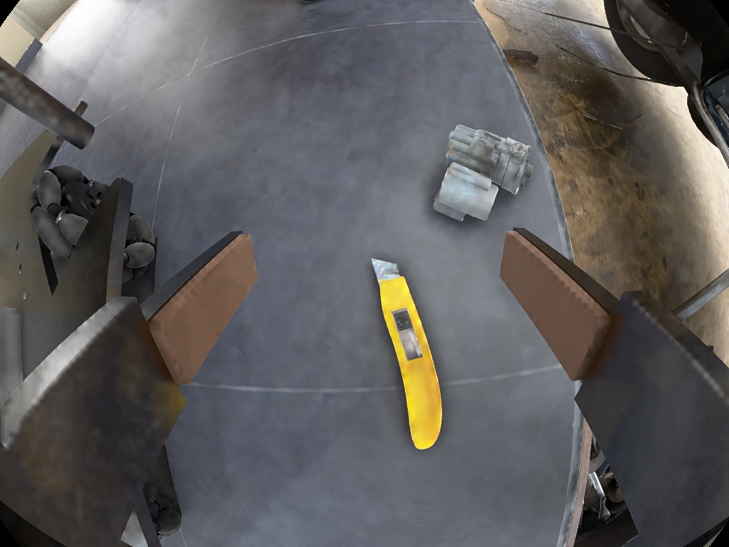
The yellow utility knife at pixel [406, 325] and the grey metal carburetor at pixel [488, 157] sit about 14 cm from each other.
From where the picture was taken, the yellow utility knife at pixel [406, 325] is about 21 cm away.
The z-distance from the camera to the grey metal carburetor at pixel [488, 157] is 20 cm.
Taking the point at [123, 191] as the reference, the point at [516, 52] is farther away by 31 cm.
By my estimate, the point at [422, 359] is 21 cm from the camera.
Taking depth into account, the point at [422, 359] and the dark wooden stick at pixel [523, 58] are 60 cm apart.
